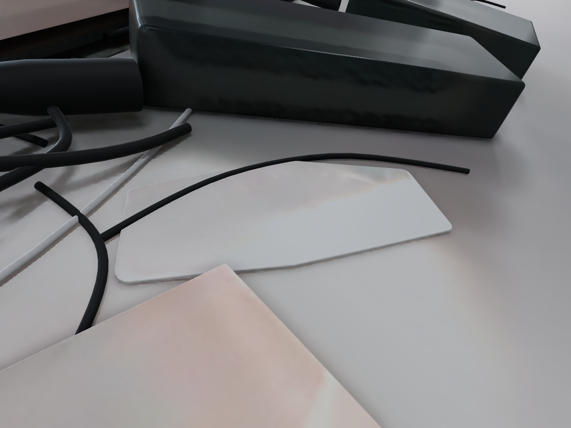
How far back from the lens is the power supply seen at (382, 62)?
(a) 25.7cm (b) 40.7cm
a
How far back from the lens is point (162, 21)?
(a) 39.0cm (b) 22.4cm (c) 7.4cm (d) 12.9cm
b
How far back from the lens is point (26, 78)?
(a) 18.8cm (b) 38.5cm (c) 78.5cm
a
